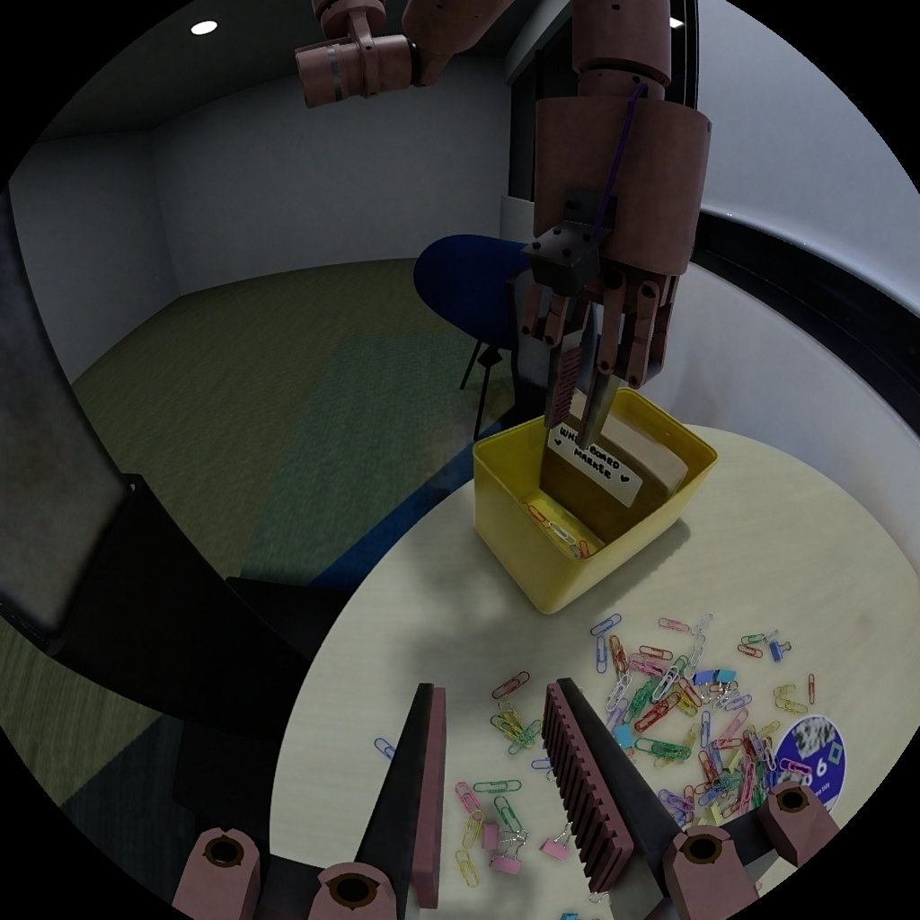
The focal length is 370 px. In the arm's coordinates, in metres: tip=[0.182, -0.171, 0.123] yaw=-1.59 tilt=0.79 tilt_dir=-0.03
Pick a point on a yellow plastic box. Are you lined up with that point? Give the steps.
Yellow plastic box: at (549, 571)
Going straight down, the gripper lands at: (471, 742)
Error right in the picture ≈ 0.054 m
Error up in the picture ≈ 0.111 m
Picture right, in the arm's axes = (cos(yaw), sin(yaw)) = (cos(-1.59), sin(-1.59)) = (-0.019, -1.000)
Picture up, in the arm's axes = (-sin(yaw), cos(yaw)) = (1.000, -0.019)
Move = error right × picture right + error up × picture up = 0.054 × (-0.019, -1.000) + 0.111 × (1.000, -0.019) = (0.110, -0.056) m
Goal = tip + move = (0.182, -0.171) + (0.110, -0.056) = (0.292, -0.227) m
Distance to move = √(0.110² + (-0.056)²) = 0.123 m
Lined up (within 0.02 m)? 0.123 ≥ 0.02, so no
